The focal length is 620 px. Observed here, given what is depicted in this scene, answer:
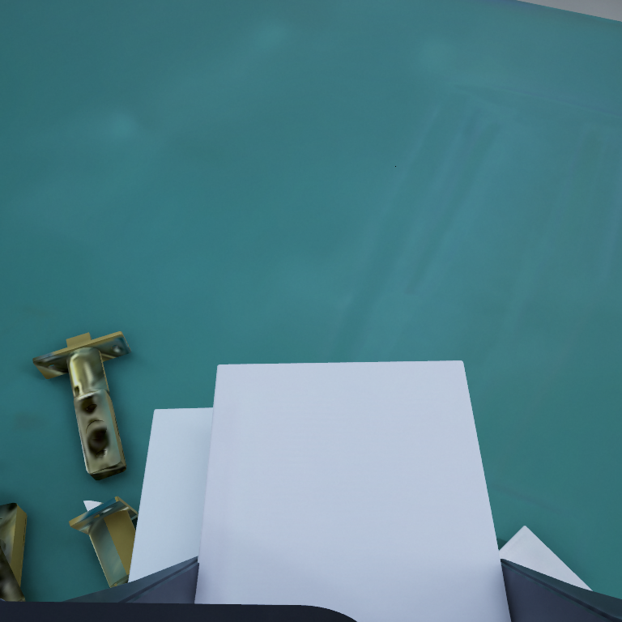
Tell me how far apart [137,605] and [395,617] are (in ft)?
0.366

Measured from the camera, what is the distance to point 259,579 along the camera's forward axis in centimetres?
14.0

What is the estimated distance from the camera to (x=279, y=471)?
15.6 cm

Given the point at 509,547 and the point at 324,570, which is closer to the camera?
the point at 324,570

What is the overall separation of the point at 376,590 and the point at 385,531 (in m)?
0.013

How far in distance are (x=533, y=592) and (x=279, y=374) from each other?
0.274 feet

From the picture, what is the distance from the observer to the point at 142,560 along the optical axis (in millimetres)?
193

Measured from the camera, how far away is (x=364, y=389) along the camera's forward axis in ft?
0.558

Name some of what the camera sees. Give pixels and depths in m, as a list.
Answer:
- brass latch [98, 450]: 0.361 m

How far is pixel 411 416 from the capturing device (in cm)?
16.5

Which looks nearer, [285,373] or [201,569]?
[201,569]

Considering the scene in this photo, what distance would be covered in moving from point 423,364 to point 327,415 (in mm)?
32

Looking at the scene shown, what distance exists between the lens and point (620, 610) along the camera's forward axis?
0.311 ft

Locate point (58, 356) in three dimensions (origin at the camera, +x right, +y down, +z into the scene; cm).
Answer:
(-16.1, 2.9, 39.3)

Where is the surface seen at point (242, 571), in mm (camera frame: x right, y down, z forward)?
(-16, 60, 141)

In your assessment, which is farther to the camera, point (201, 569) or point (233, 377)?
point (233, 377)

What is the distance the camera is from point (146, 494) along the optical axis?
8.10 inches

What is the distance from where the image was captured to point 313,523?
148 mm
